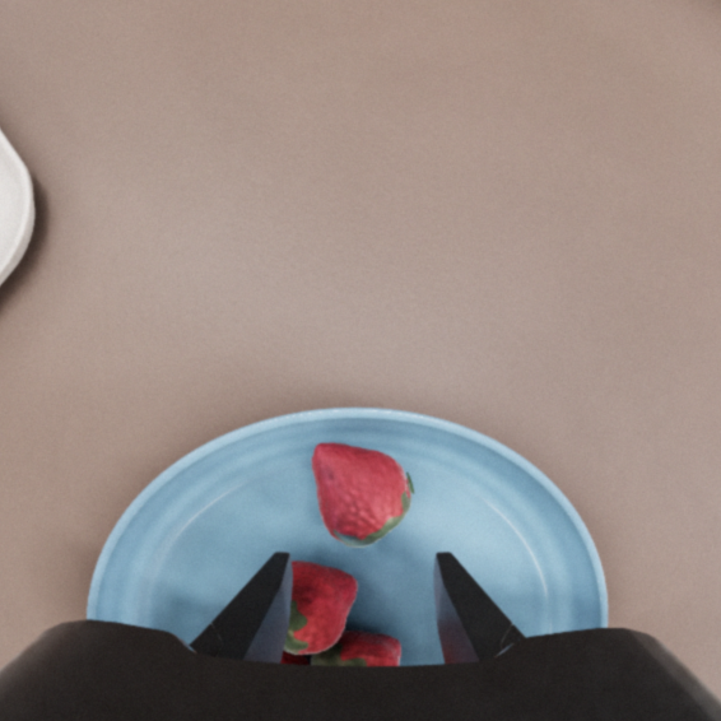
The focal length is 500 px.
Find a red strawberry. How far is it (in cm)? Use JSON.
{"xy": [372, 510], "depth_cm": 14.8}
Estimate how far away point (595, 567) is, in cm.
15.8
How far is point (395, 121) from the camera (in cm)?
20.0
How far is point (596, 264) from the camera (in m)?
0.204
